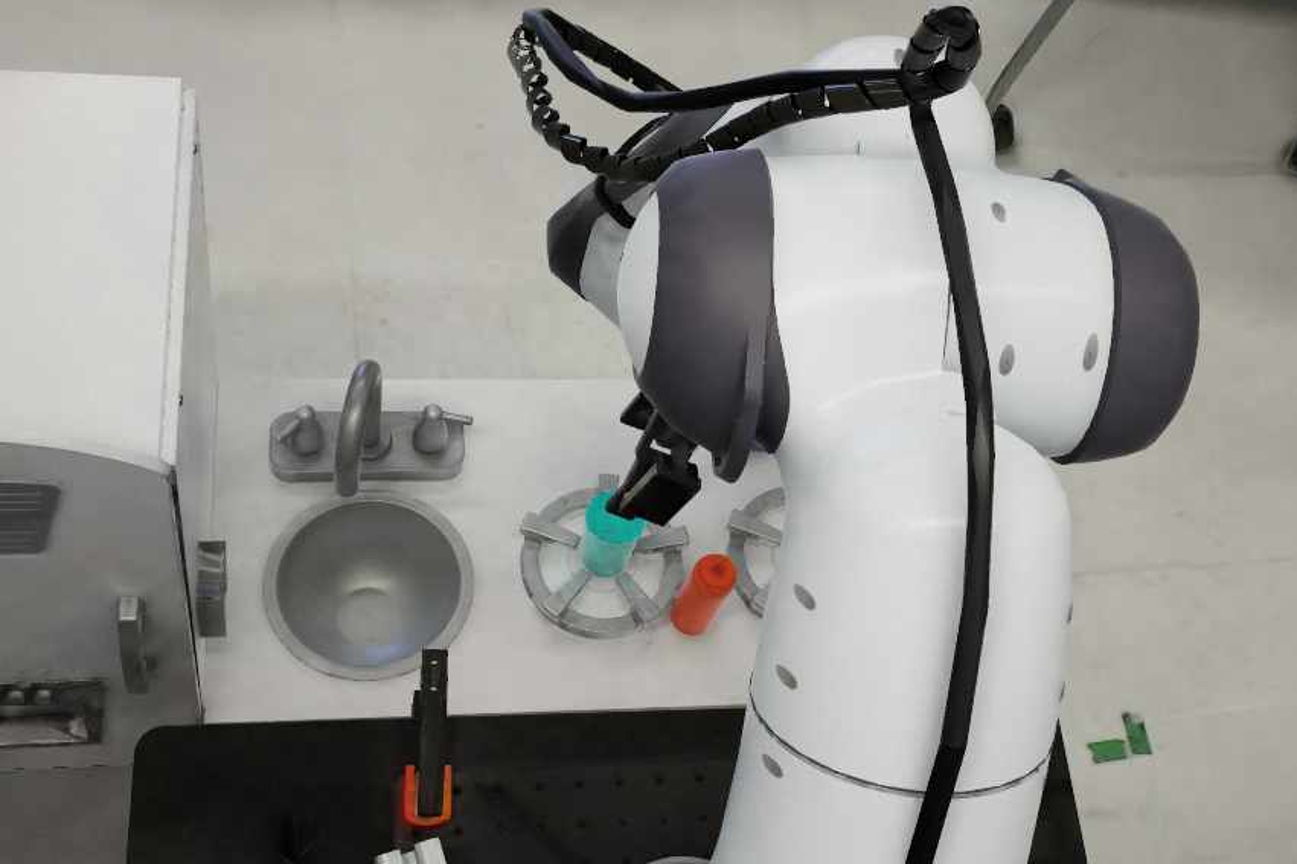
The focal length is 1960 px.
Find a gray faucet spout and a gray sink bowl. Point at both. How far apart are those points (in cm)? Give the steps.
Gray faucet spout: pixel (369, 378), depth ≈ 147.7 cm
Gray sink bowl: pixel (355, 620), depth ≈ 160.4 cm
Difference across the image ≈ 20.8 cm
Depth difference = 160.4 - 147.7 = 12.7 cm
Distance = √(difference across the image² + depth difference²) = √(20.8² + 12.7²) = 24.4 cm
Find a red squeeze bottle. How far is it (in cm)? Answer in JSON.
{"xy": [685, 614], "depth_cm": 156.4}
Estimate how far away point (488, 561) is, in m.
1.591
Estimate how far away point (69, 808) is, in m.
1.590
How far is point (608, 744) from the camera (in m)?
1.260
